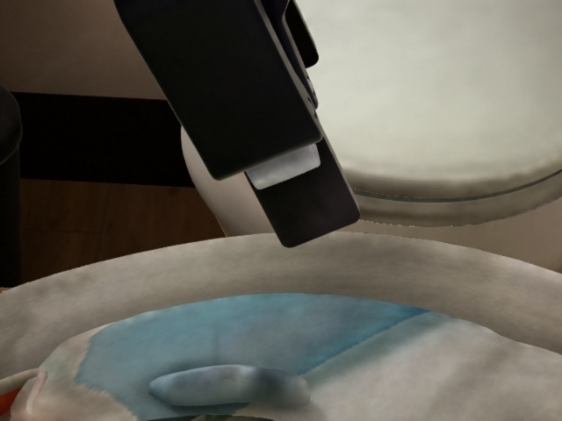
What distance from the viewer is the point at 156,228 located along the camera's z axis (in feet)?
7.189

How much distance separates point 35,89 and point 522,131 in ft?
3.017

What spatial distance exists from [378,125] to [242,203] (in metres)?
0.124

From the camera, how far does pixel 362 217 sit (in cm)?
137.3

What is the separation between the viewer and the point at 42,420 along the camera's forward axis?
1.951ft

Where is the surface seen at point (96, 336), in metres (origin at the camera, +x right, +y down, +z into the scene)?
(-0.059, 0.040, 0.628)

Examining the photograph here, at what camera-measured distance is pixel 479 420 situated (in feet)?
2.031

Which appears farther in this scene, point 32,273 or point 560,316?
point 32,273

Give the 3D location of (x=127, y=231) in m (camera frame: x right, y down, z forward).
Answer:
(-0.170, 0.023, 2.184)

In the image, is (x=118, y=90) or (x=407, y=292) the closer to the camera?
(x=407, y=292)

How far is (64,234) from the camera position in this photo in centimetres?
217.2

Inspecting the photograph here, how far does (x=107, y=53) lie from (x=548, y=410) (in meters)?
1.600

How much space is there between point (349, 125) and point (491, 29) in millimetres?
200

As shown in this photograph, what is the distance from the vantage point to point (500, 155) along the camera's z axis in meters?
1.383

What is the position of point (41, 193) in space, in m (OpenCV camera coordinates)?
(-0.273, -0.020, 2.243)

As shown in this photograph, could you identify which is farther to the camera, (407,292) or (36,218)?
(36,218)

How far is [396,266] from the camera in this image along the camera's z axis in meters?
0.685

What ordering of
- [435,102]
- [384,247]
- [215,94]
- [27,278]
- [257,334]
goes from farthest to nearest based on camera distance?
[27,278]
[435,102]
[384,247]
[257,334]
[215,94]

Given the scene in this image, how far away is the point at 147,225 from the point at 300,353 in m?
1.570

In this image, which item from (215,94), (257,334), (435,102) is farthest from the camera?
(435,102)

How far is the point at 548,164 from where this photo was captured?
1.389 m

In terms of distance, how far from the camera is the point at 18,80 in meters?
2.206

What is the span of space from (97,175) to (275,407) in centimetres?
167.2
